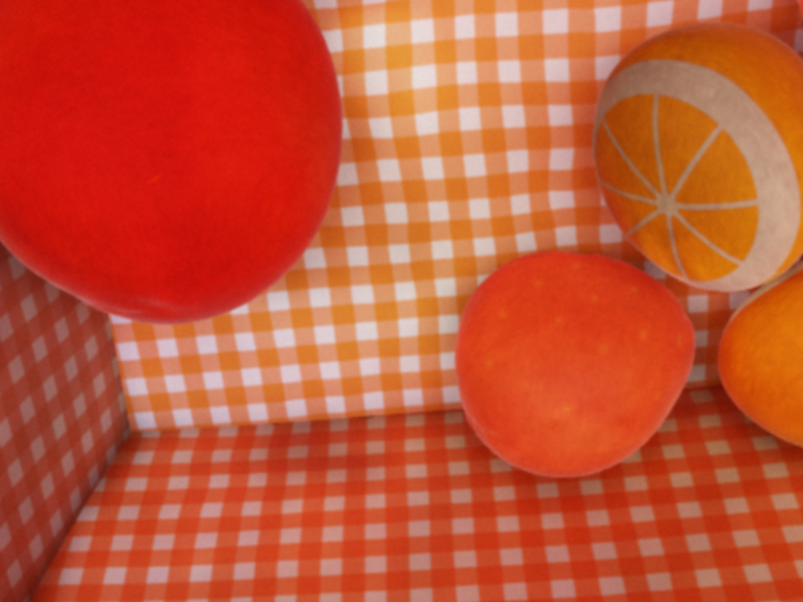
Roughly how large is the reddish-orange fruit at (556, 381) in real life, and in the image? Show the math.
True size ≈ 5.4 cm
Edges: (515, 465), (617, 260)
Size in the image = √((617 − 515)² + (465 − 260)²) = 229 px
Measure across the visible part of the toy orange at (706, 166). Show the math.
True size ≈ 5.3 cm
Edges: (706, 22), (706, 289)
Size in the image = 289 − 22 = 267 px
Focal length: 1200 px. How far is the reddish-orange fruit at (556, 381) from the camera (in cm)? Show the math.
Depth = focal length × true size / size in the image = 1200 × 5.4 / 229 = 28.3 cm
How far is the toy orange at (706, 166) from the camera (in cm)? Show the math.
Depth = focal length × true size / size in the image = 1200 × 5.3 / 267 = 23.8 cm
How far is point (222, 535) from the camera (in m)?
0.297
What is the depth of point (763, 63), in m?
0.234
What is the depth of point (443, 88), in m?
0.279
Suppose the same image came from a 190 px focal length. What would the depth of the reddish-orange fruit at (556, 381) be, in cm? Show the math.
Depth = focal length × true size / size in the image = 190 × 5.4 / 229 = 4.5 cm
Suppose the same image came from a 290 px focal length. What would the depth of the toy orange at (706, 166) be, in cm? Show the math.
Depth = focal length × true size / size in the image = 290 × 5.3 / 267 = 5.8 cm
